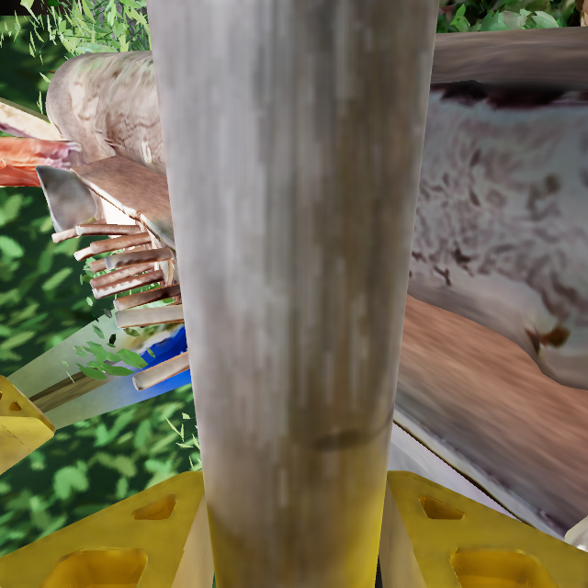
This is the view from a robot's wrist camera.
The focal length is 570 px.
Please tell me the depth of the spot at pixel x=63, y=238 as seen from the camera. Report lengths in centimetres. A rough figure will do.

53 cm from the camera.

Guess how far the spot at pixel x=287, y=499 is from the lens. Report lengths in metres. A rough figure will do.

Approximately 0.07 m.

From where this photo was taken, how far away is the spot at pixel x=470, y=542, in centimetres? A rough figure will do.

Around 7 cm.

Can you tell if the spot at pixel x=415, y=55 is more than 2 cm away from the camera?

yes

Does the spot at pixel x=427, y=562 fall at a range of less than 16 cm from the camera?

yes

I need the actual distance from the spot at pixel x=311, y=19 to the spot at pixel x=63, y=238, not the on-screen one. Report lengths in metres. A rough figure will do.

Best guess: 0.53 m.

